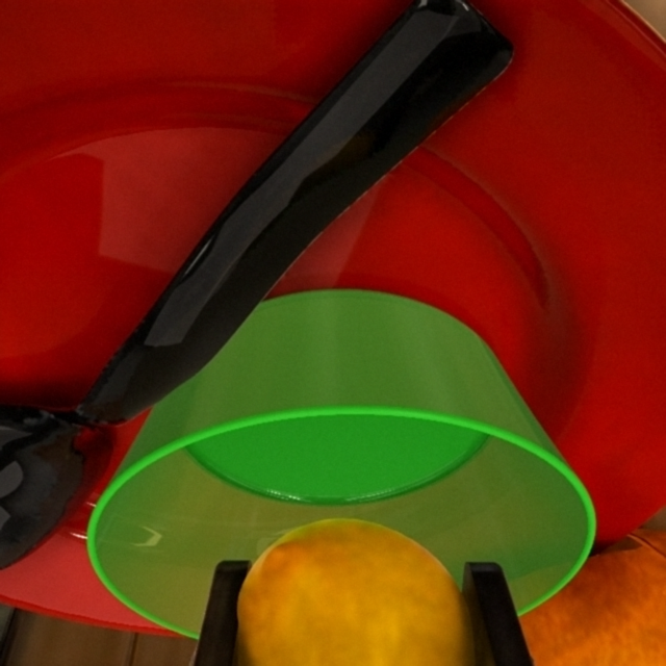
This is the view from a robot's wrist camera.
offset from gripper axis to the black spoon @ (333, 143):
Left by 0.005 m and up by 0.084 m.
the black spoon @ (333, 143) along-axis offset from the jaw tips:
0.017 m.
